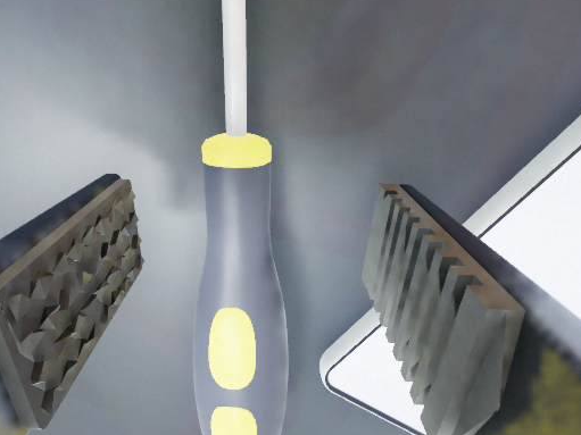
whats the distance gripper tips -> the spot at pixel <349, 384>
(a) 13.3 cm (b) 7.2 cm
(b)
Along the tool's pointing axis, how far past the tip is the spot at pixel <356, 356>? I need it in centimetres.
1.1 cm
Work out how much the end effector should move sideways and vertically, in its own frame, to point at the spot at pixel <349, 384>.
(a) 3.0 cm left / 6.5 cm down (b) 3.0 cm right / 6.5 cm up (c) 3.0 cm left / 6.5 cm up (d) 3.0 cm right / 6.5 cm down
(d)
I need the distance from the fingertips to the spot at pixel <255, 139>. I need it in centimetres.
2.0 cm
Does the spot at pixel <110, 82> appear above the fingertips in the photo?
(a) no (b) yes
(b)
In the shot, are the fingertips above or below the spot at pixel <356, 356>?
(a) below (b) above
(b)
